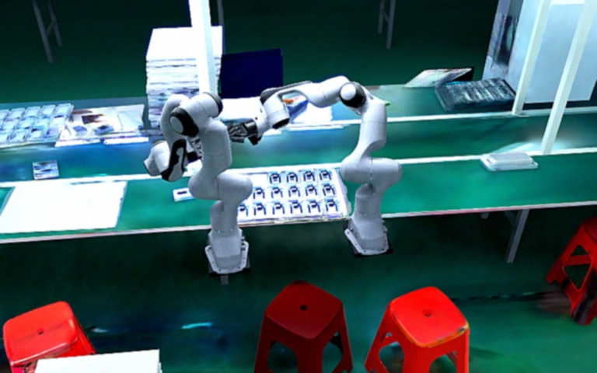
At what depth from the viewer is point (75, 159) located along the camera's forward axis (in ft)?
10.145

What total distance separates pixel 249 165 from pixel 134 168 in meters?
0.606

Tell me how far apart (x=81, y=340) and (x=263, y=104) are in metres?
1.336

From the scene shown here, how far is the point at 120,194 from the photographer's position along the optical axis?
2.818 metres

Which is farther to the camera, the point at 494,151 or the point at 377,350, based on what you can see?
the point at 494,151

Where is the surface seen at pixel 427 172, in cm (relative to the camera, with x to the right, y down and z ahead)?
(67.2, -7.5, 297.9)

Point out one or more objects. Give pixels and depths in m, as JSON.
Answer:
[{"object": "metal upright post", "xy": [198, 34], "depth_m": 2.508}, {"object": "red plastic stool", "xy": [409, 317], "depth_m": 2.616}]

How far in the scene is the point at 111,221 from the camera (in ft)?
8.720

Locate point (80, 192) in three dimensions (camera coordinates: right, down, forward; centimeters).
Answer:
(-107.6, 2.9, 283.2)

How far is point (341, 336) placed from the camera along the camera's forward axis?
2751 millimetres

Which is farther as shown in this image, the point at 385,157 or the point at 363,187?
the point at 385,157

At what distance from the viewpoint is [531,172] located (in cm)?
297.5

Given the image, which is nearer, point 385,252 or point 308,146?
point 385,252

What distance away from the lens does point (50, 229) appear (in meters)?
2.609

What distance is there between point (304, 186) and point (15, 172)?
4.978 feet

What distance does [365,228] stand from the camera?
8.066 ft

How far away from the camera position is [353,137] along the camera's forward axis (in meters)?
3.279

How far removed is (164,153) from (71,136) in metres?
1.100
